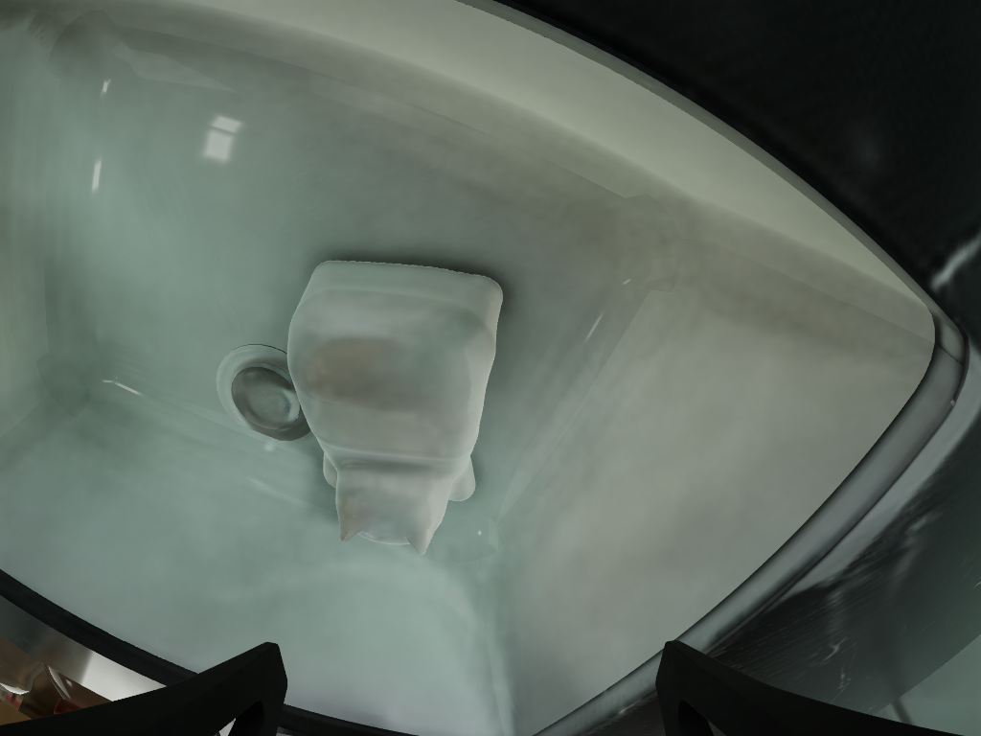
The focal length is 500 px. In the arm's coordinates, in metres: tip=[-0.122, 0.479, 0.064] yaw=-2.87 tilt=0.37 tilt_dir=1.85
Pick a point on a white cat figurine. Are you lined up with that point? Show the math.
White cat figurine: pixel (375, 400)
Going straight down, the gripper lands at: (477, 392)
Offset right in the picture ≈ -0.038 m
Offset up in the picture ≈ 0.003 m
Picture right, in the arm's axes = (cos(yaw), sin(yaw)) = (cos(-2.87), sin(-2.87)) = (-0.963, -0.268)
Picture up, in the arm's axes = (-sin(yaw), cos(yaw)) = (0.268, -0.963)
Move = offset right × picture right + offset up × picture up = -0.038 × (-0.963, -0.268) + 0.003 × (0.268, -0.963) = (0.037, 0.007) m
Target = tip + move = (-0.122, 0.479) + (0.037, 0.007) = (-0.085, 0.486) m
Distance to move = √(0.037² + 0.007²) = 0.038 m
Lined up (within 0.02 m)? 0.038 ≥ 0.02, so no
